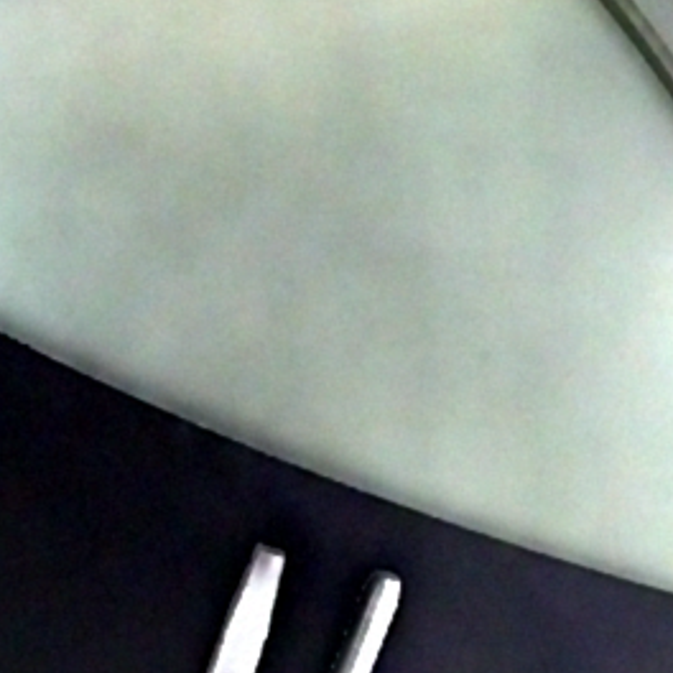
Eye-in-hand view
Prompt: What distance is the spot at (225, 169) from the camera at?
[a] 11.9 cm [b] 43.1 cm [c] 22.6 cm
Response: [a] 11.9 cm

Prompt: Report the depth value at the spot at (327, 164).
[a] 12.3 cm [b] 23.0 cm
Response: [a] 12.3 cm

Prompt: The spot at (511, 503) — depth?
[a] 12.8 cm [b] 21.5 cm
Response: [a] 12.8 cm

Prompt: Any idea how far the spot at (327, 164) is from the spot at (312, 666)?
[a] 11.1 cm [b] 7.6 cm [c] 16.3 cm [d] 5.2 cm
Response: [a] 11.1 cm

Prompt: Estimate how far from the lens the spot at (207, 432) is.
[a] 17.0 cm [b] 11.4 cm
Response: [b] 11.4 cm

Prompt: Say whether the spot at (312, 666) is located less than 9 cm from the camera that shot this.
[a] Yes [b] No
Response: [b] No

